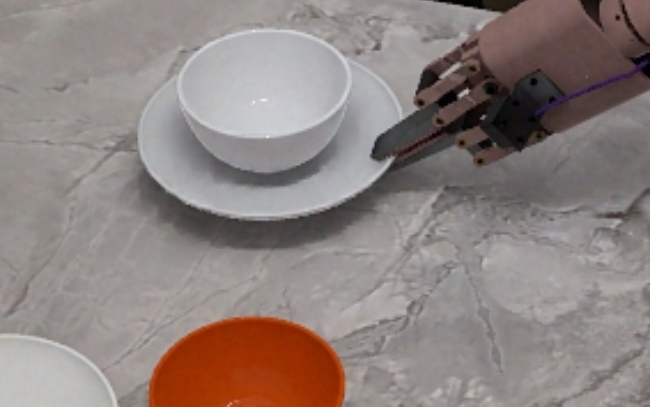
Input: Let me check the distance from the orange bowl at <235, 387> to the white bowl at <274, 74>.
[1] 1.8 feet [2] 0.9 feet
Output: 2
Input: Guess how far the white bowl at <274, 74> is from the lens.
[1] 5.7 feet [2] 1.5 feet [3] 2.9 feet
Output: 1
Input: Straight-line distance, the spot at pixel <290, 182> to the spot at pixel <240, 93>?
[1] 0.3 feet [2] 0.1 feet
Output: 1
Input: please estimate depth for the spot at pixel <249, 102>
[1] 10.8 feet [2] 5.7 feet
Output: 2
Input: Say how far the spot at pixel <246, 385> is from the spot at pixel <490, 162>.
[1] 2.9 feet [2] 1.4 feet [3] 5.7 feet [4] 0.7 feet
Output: 4
